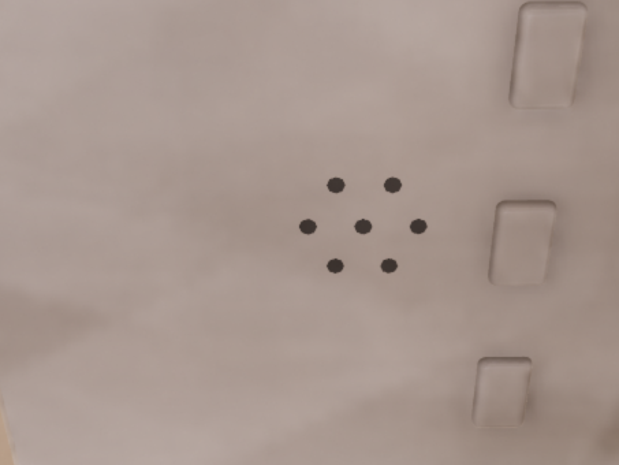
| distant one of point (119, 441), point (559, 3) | Point (119, 441) |
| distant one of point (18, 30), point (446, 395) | Point (446, 395) |
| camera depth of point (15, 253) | 0.100 m |
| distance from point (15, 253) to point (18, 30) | 0.024 m |
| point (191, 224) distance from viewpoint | 0.098 m |
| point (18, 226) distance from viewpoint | 0.098 m |
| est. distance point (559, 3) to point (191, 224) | 0.040 m |
